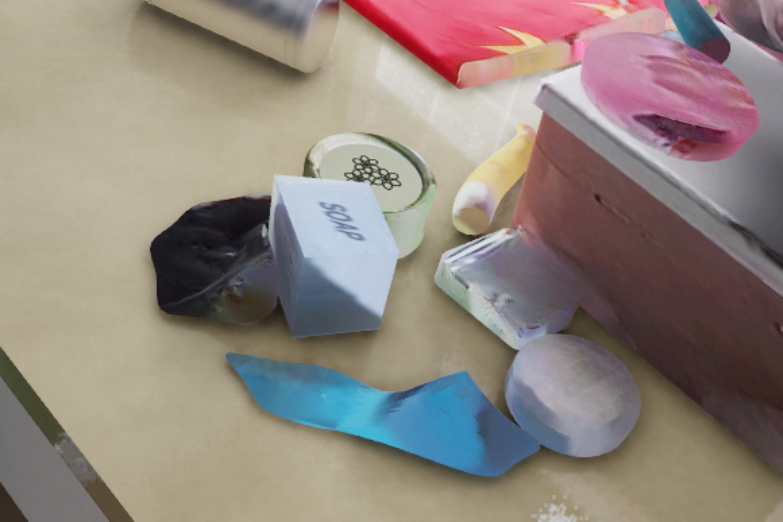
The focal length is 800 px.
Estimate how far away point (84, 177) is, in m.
0.500
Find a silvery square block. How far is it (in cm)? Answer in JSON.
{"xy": [479, 277], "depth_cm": 50.4}
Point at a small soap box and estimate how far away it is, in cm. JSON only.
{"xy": [308, 225], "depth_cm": 42.9}
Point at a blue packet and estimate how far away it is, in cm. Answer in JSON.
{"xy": [435, 412], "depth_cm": 40.6}
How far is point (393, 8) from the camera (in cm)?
70.0
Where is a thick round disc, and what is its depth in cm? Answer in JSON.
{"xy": [562, 389], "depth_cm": 46.4}
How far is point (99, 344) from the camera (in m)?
0.425
